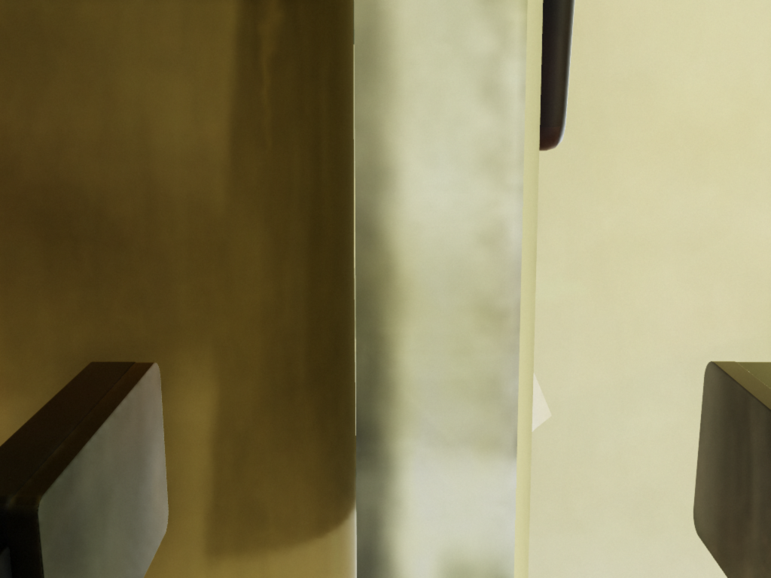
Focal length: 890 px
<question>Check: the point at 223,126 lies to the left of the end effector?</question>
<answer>Yes</answer>
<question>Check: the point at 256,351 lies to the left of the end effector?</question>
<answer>Yes</answer>
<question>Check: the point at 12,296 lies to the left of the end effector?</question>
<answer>Yes</answer>
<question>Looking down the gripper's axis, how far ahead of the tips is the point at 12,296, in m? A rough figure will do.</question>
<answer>Roughly 0.03 m</answer>
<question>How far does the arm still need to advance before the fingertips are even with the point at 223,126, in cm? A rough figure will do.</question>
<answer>Roughly 4 cm</answer>
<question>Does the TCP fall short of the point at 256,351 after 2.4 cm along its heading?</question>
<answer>Yes</answer>
